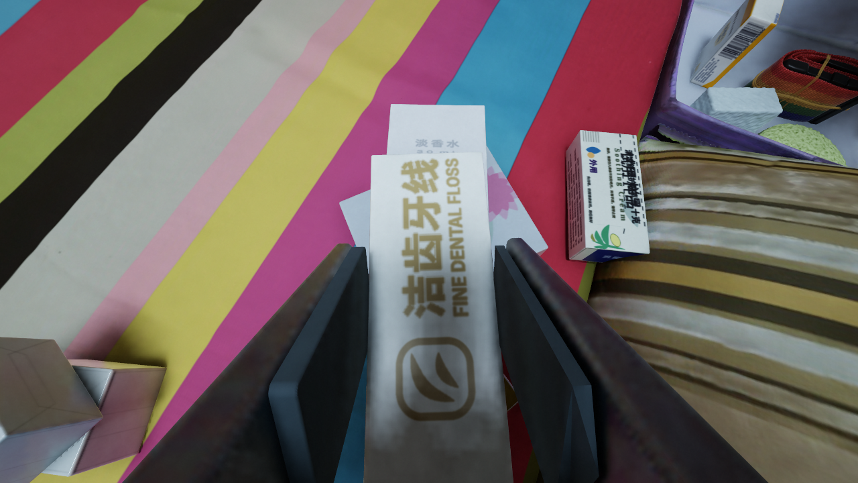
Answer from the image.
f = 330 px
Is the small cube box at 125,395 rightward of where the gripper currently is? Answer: no
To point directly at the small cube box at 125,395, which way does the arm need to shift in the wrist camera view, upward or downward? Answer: down
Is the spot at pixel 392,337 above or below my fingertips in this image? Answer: below
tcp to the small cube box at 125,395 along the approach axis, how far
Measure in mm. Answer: 48 millimeters
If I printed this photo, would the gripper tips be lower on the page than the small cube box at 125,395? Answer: no
